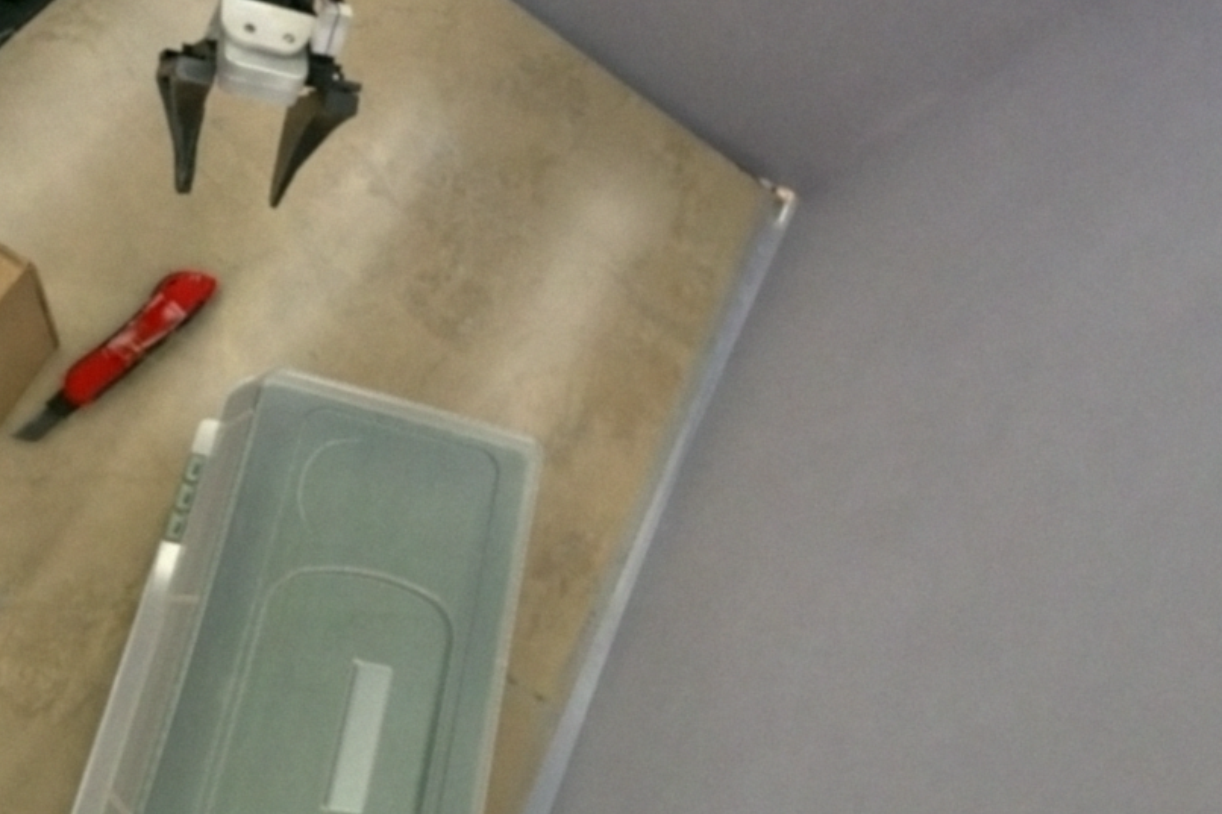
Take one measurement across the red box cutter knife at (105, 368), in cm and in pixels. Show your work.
Physical span ≈ 18.1 cm
Endpoints: (31, 440), (204, 274)
Span in pixels = √((204 - 31)² + (440 - 274)²) = 240 px
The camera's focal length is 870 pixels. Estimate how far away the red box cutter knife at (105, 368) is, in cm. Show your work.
Distance = focal length × physical span / span in pixels = 870 × 18.1 / 240 = 65.6 cm
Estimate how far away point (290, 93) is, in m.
0.462
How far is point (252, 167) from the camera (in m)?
0.803
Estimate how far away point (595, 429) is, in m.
0.842
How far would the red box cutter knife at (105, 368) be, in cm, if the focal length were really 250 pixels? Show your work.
Distance = focal length × physical span / span in pixels = 250 × 18.1 / 240 = 18.9 cm
